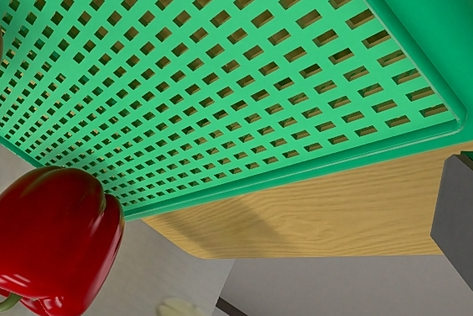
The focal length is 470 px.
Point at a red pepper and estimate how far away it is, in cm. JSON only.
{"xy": [81, 229], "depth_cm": 24.2}
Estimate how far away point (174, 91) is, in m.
0.18
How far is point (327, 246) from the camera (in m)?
0.47
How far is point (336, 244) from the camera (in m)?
0.46
